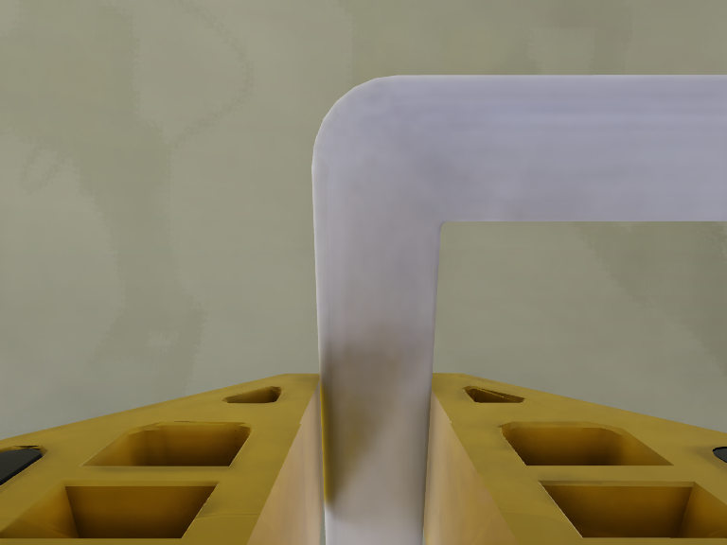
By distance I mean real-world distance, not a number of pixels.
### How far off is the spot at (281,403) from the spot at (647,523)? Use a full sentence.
Between the spot at (647,523) and the spot at (281,403), the distance is 34 mm.

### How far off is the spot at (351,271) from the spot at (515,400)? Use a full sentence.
Between the spot at (515,400) and the spot at (351,271), the distance is 22 mm.

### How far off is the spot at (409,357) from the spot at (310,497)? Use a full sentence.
Between the spot at (310,497) and the spot at (409,357), the distance is 18 mm.

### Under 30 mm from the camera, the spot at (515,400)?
no

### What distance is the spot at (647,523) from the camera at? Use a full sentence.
The distance between the lens and the spot at (647,523) is 46 mm.

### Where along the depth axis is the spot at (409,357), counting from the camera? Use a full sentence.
The camera's distance to the spot at (409,357) comes out to 66 mm.

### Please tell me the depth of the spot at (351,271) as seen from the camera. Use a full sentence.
The spot at (351,271) appears at a camera distance of 62 mm.

